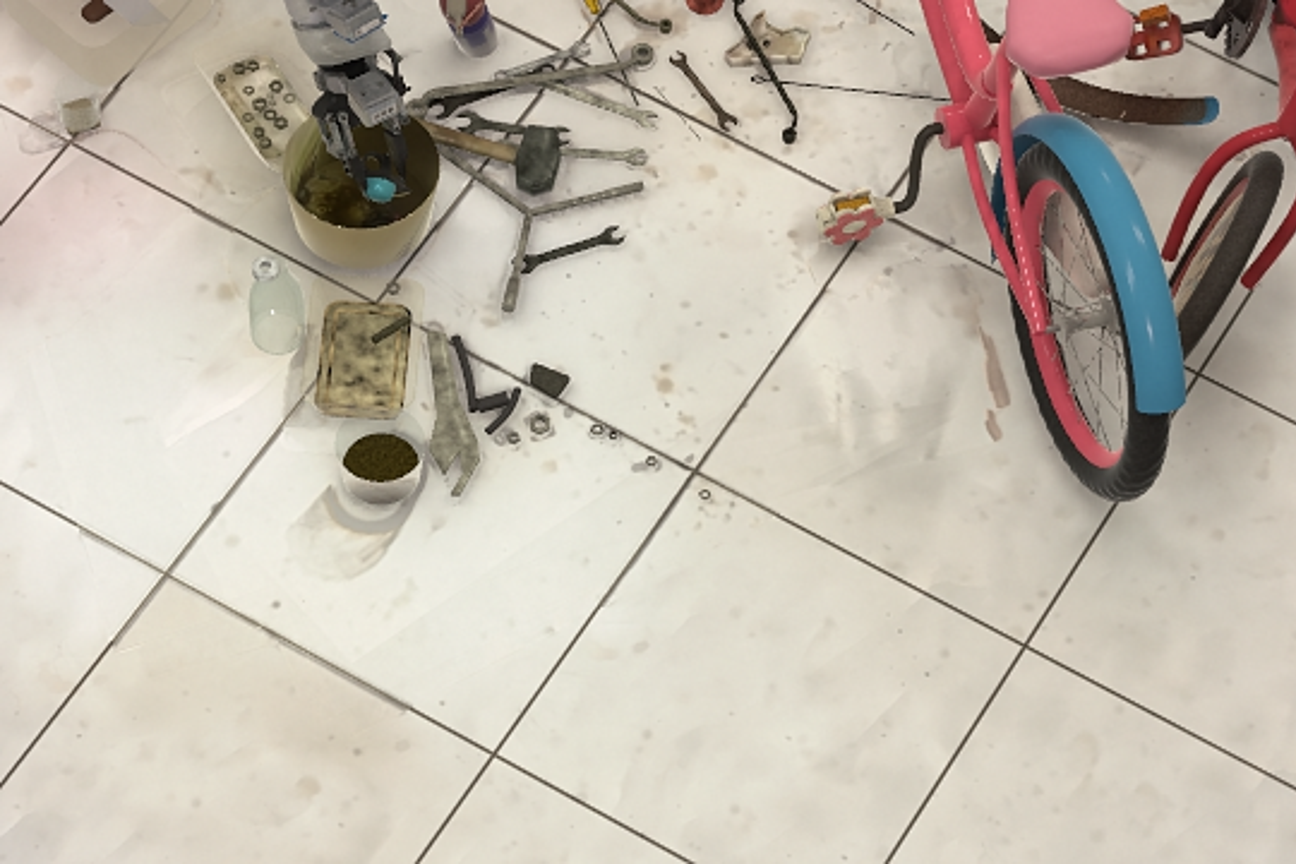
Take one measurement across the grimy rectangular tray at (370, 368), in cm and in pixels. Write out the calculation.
Physical size ≈ 11.8 cm
Opposite edges: (304, 341), (419, 352)
Size in pixels = sqrt((419 - 304)^2 + (352 - 341)^2) = 116 px
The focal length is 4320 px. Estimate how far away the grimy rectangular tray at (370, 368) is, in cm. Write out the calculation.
Depth = focal length * physical size / size in pixels = 4320 * 11.8 / 116 = 439.4 cm
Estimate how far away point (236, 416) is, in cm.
441.7
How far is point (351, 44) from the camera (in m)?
4.339
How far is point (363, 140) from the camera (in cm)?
457.3
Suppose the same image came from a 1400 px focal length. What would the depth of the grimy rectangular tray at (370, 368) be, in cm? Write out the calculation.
Depth = focal length * physical size / size in pixels = 1400 * 11.8 / 116 = 142.4 cm
